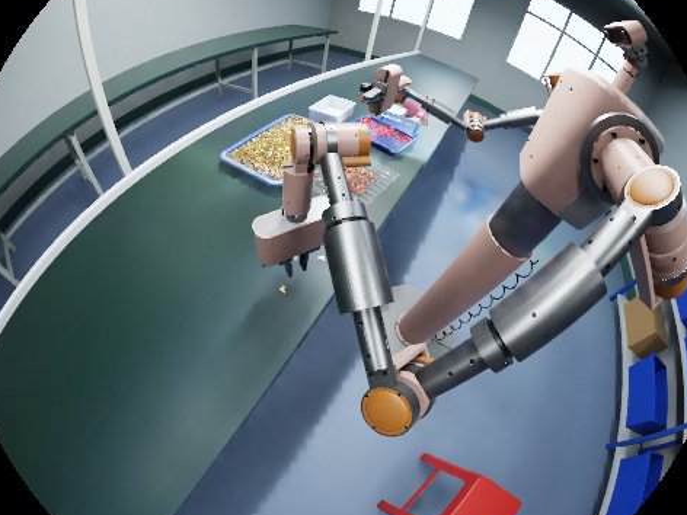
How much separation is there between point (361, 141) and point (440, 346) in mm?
1250

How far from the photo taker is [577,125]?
299 millimetres

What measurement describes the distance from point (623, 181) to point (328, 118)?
0.944 m

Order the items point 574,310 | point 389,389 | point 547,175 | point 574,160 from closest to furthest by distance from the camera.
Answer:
point 574,310, point 389,389, point 574,160, point 547,175

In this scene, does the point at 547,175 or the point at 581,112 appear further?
the point at 547,175

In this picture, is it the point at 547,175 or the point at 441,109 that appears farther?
the point at 441,109

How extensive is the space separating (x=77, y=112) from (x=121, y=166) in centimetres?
128.6

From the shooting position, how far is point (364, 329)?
25.8cm

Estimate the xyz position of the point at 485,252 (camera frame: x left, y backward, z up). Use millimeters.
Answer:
(-403, -689, 14)

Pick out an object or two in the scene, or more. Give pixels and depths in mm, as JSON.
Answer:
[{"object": "clear plastic tray", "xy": [387, 178], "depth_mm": 826}]

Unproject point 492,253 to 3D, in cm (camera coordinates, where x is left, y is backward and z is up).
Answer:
(-41.5, -66.7, 1.0)

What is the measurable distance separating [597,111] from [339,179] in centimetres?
45.2

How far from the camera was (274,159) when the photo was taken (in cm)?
74.9

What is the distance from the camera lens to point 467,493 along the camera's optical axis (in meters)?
0.551

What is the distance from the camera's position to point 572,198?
391 mm

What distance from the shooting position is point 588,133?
0.864 feet

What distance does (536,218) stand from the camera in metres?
0.527

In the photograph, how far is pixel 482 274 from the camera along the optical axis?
0.729m
